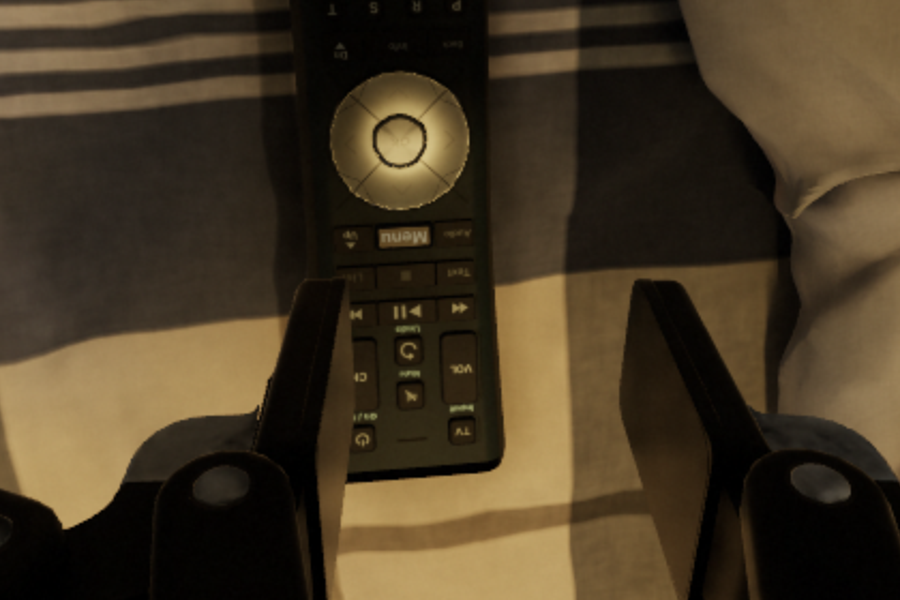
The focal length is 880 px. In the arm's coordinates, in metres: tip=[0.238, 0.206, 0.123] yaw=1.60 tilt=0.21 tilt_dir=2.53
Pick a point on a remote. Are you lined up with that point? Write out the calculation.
Remote: at (365, 54)
Where the gripper would land: (412, 178)
Gap right in the image ≈ -0.011 m
Gap up in the image ≈ 0.030 m
Image right, in the arm's axes = (cos(yaw), sin(yaw)) = (cos(1.60), sin(1.60)) = (-0.029, 1.000)
Image up, in the arm's axes = (-sin(yaw), cos(yaw)) = (-1.000, -0.029)
Move = gap right × image right + gap up × image up = -0.011 × (-0.029, 1.000) + 0.030 × (-1.000, -0.029) = (-0.030, -0.012) m
Target = tip + move = (0.238, 0.206) + (-0.030, -0.012) = (0.208, 0.194) m
Distance to move = √((-0.030)² + (-0.012)²) = 0.032 m
Lined up (within 0.02 m)? 0.032 ≥ 0.02, so no
